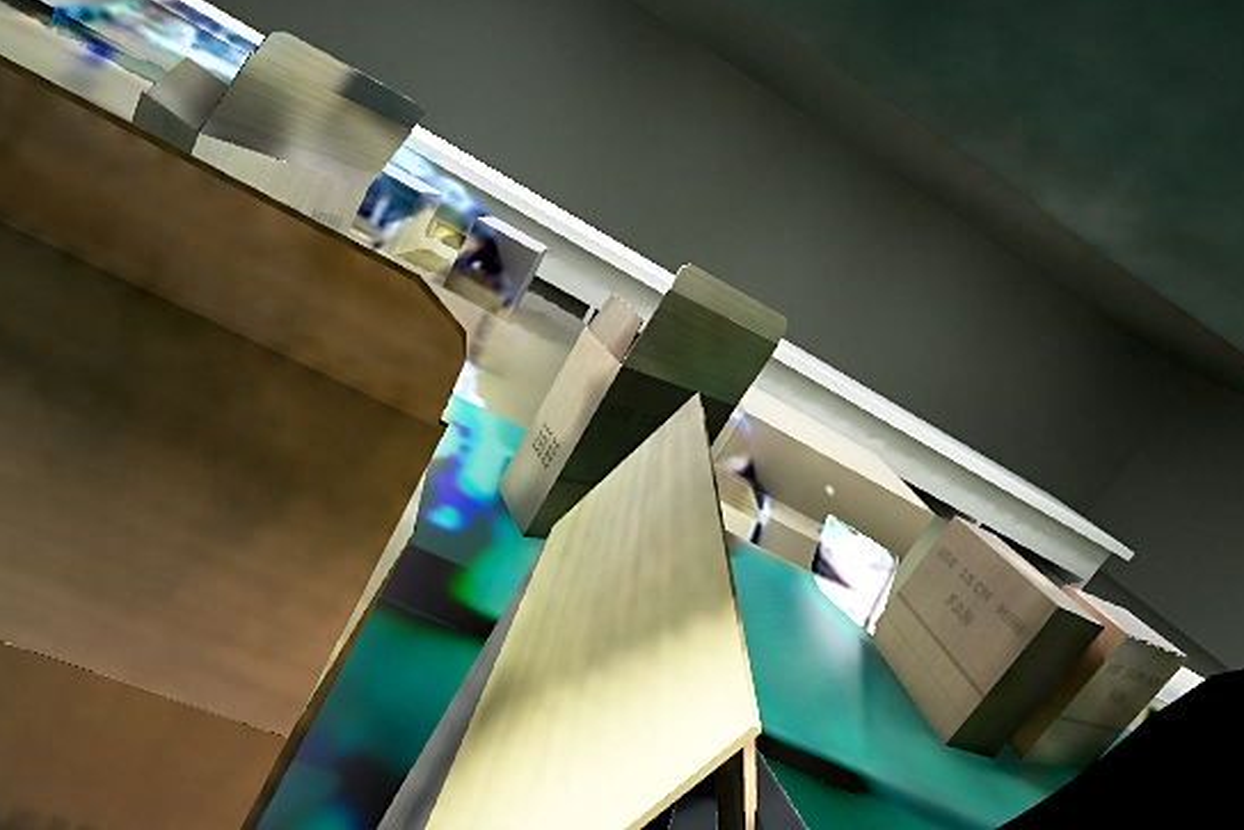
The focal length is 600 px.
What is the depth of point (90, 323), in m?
0.10
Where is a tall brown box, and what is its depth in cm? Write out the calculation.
Location: (977, 593)
Endpoints: (917, 706), (1034, 567)
Apparent size = √((1034 − 917)² + (706 − 567)²) = 182 px
Physical size ≈ 24.7 cm
Distance = focal length × physical size ÷ apparent size = 600 × 24.7 ÷ 182 = 81.4 cm
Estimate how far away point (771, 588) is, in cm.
90.3
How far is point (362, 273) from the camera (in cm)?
9.0
